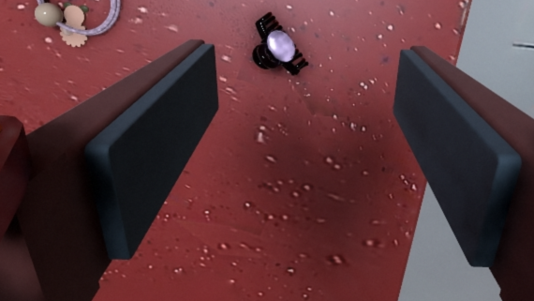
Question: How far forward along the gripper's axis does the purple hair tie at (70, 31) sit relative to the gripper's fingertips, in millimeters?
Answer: 130

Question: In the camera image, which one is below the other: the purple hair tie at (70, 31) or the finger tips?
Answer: the finger tips

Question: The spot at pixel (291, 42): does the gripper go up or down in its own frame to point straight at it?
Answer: down

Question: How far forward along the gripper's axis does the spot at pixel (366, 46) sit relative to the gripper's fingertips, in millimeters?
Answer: 140

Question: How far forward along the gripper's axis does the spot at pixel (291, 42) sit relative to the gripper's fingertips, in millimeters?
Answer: 126

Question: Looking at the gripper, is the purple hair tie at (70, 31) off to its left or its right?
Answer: left

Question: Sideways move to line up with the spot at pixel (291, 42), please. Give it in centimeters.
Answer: 1 left

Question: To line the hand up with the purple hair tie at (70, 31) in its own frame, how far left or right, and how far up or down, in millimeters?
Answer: 149 left; 13 down

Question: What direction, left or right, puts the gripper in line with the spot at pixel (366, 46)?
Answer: right

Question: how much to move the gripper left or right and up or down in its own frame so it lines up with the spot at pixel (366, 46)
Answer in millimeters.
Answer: 38 right; 25 down

